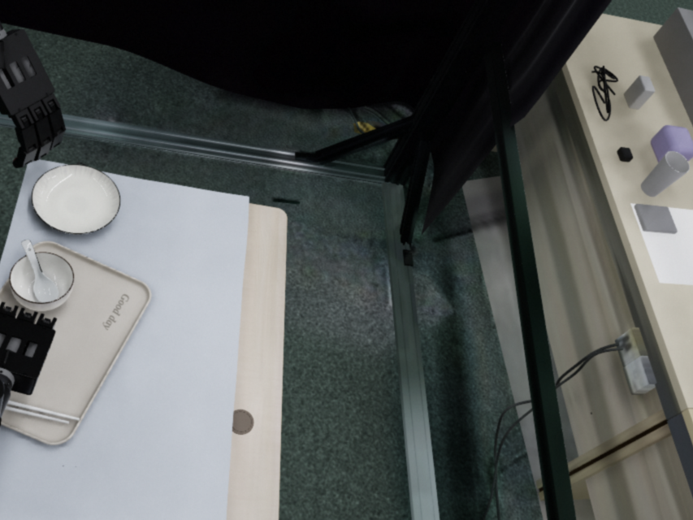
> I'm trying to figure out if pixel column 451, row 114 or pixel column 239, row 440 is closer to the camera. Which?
pixel column 239, row 440
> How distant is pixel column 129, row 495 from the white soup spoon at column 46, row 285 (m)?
0.45
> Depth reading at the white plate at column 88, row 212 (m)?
1.64
